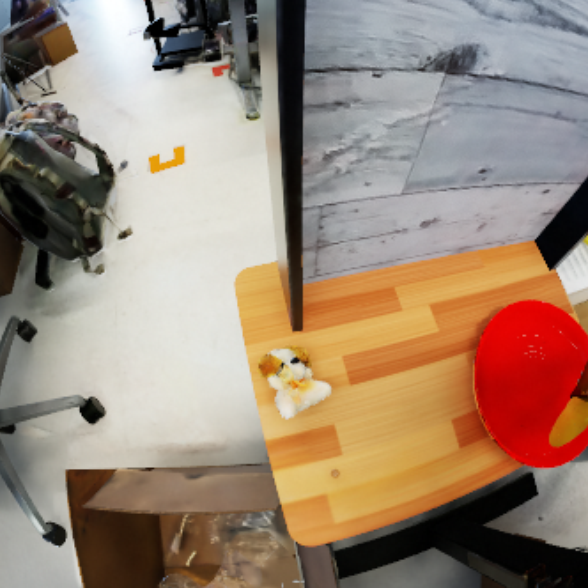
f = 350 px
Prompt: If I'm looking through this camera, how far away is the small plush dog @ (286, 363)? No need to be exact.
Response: 29 centimeters.

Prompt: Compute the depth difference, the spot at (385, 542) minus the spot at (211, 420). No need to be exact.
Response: -17 centimeters.

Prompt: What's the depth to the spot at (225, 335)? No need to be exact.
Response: 94 centimeters.

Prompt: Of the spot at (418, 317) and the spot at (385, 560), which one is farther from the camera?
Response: The spot at (385, 560).

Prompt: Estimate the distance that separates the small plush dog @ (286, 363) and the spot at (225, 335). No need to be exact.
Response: 68 centimeters.

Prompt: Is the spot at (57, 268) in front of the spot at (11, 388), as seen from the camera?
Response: Nope.

